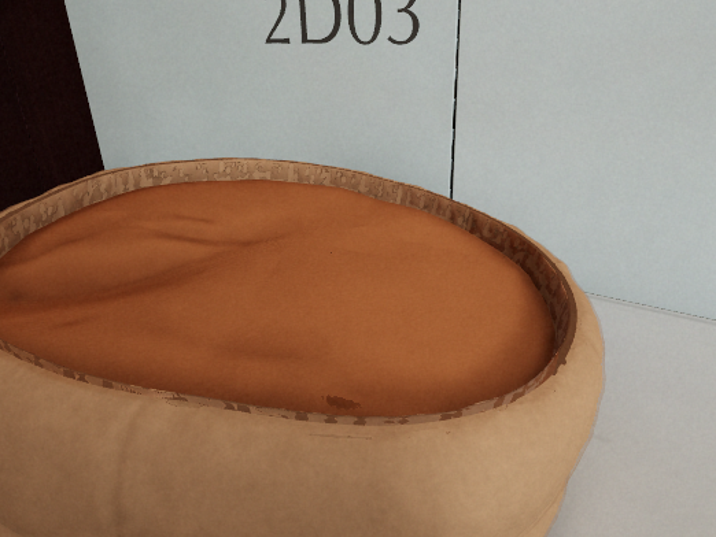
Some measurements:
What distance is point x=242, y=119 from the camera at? Approx. 408 millimeters
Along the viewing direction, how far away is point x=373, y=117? Approx. 345 millimeters
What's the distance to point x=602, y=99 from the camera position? Approx. 268 millimeters
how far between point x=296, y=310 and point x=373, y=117 Approx. 226 millimeters
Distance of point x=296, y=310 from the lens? Approx. 153 millimeters
